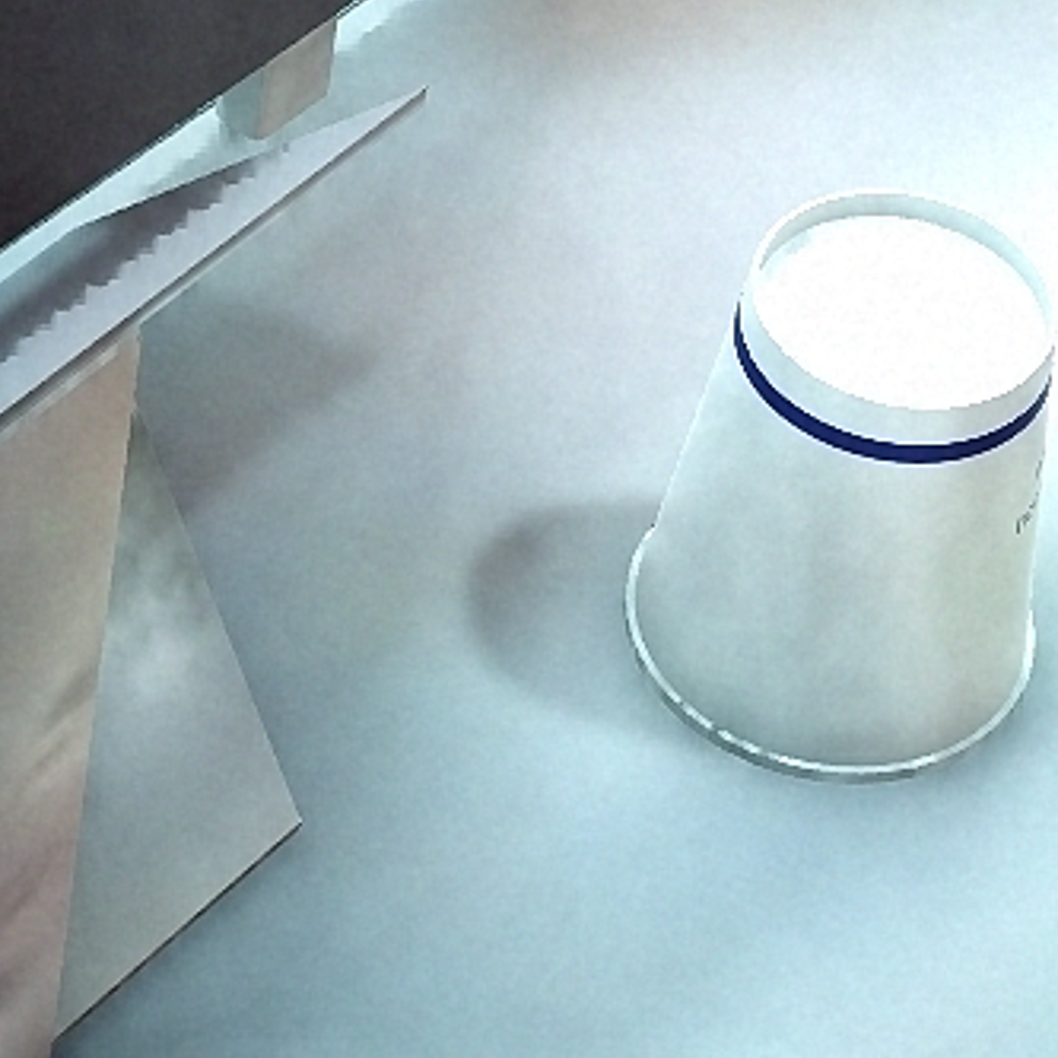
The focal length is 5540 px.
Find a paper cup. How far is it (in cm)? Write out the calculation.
Pixel: (919, 446)
Opposite edges: (811, 781), (877, 187)
Span in the image = sqrt((877 - 811)^2 + (781 - 187)^2) = 598 px
Real span ≈ 10.9 cm
Depth = focal length * real span / span in the image = 5540 * 10.9 / 598 = 101.0 cm
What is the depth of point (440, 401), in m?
1.06
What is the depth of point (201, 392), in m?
1.06
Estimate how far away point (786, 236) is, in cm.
98.8
